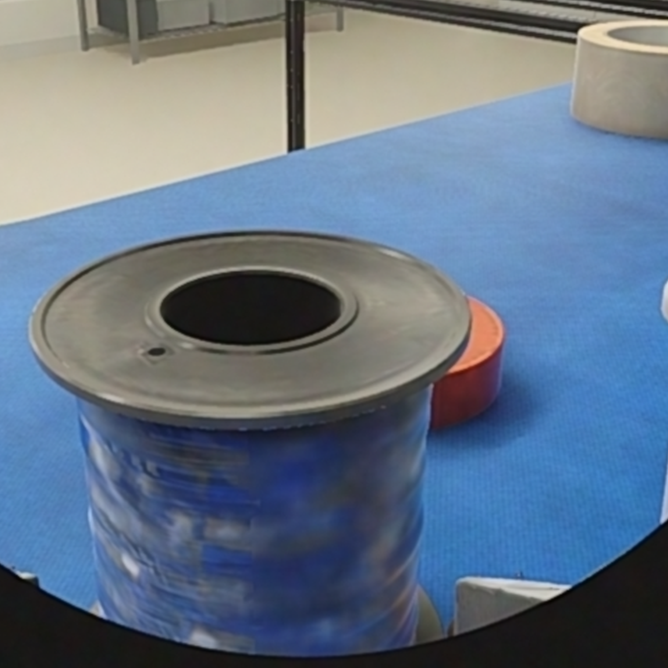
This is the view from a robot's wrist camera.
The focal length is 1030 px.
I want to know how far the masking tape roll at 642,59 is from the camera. 59.0 centimetres
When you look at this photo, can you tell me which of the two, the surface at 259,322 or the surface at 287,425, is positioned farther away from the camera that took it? the surface at 259,322
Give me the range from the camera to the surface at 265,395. 16.1 centimetres
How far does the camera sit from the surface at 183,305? 20.1 centimetres
